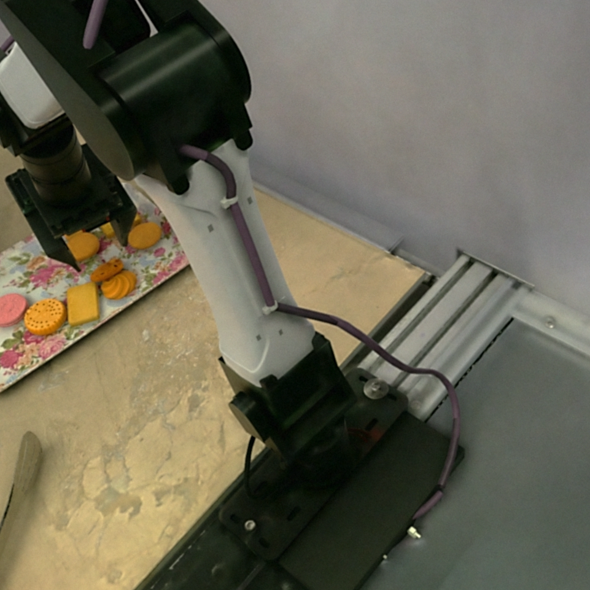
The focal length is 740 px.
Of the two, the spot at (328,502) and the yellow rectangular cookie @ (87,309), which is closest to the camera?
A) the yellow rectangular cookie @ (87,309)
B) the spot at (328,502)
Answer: B
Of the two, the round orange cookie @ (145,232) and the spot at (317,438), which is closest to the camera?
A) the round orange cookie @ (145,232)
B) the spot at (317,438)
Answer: B
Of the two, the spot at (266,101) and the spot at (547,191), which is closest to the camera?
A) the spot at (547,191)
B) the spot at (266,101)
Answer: A
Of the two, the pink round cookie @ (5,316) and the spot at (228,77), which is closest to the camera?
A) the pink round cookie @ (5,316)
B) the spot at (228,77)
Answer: B
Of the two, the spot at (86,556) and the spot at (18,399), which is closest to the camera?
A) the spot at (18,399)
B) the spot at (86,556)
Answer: B
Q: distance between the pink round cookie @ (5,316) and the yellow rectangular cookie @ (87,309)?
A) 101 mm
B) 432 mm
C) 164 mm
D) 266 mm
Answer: A
